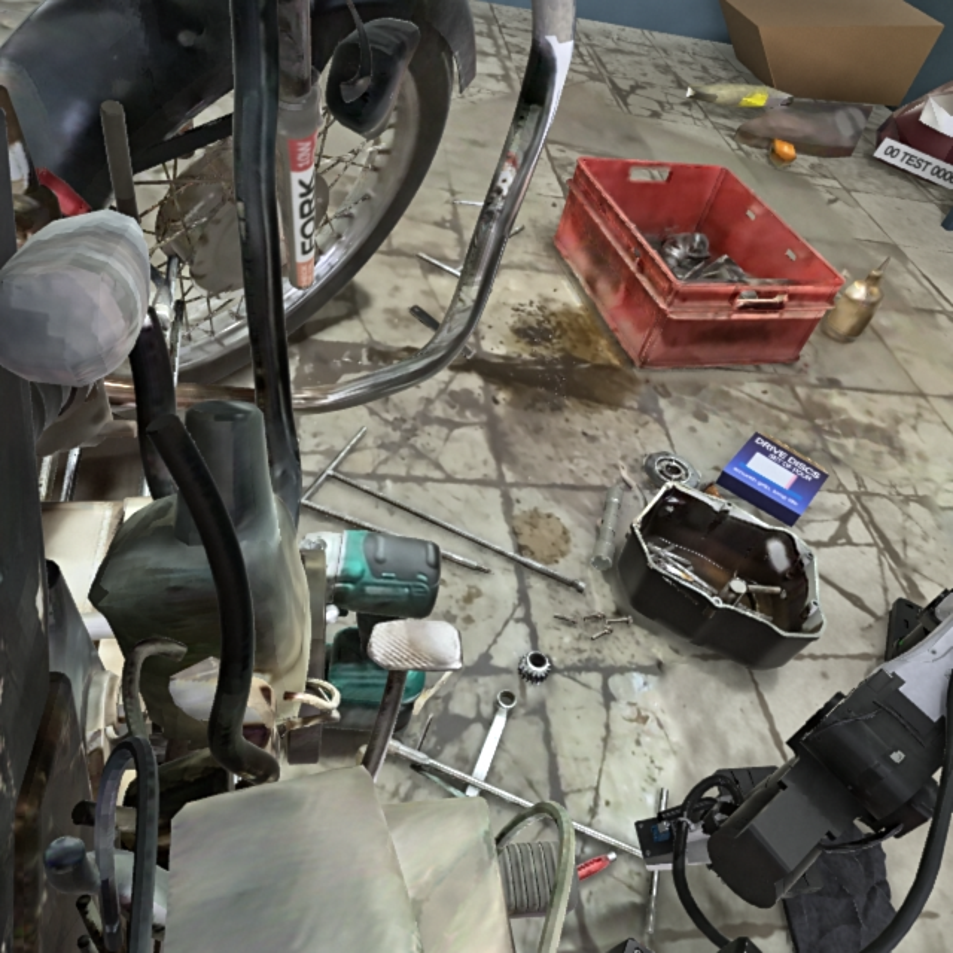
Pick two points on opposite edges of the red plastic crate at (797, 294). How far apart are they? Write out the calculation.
Physical size ≈ 50.4 cm
Opposite edges: (564, 259), (843, 277)
Size in the image = sqrt((843 - 564)^2 + (277 - 259)^2) = 280 px
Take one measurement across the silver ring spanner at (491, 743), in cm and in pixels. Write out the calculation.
Physical size ≈ 10.2 cm
Opposite edges: (480, 779), (509, 690)
Size in the image = sqrt((509 - 480)^2 + (779 - 690)^2) = 94 px
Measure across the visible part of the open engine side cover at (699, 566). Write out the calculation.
Physical size ≈ 24.7 cm
Opposite edges: (626, 532), (826, 627)
Size in the image = sqrt((826 - 626)^2 + (627 - 532)^2) = 221 px
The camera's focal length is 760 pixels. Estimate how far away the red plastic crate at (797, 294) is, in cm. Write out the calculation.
Depth = focal length * physical size / size in the image = 760 * 50.4 / 280 = 136.8 cm
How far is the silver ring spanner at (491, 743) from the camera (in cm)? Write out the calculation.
Depth = focal length * physical size / size in the image = 760 * 10.2 / 94 = 82.5 cm
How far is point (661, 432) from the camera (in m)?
1.208
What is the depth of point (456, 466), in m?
1.065
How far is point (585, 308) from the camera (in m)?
1.415
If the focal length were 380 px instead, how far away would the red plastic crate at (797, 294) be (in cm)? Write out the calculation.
Depth = focal length * physical size / size in the image = 380 * 50.4 / 280 = 68.4 cm
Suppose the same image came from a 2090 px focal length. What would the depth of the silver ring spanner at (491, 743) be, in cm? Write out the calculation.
Depth = focal length * physical size / size in the image = 2090 * 10.2 / 94 = 226.8 cm
